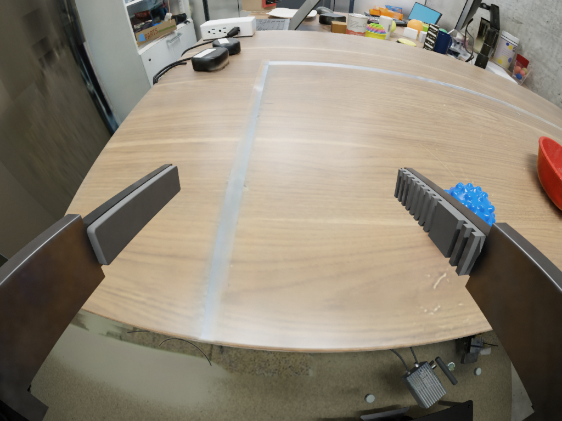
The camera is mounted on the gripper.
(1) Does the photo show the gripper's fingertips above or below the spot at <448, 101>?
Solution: below
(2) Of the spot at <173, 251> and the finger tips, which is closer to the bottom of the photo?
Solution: the spot at <173, 251>
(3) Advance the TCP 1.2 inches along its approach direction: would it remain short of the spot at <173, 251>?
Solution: yes
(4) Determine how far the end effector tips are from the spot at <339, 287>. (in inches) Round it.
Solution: ~5 inches
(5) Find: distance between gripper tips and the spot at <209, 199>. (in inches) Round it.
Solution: ~6 inches
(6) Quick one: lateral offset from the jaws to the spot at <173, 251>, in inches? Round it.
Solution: left 4 inches
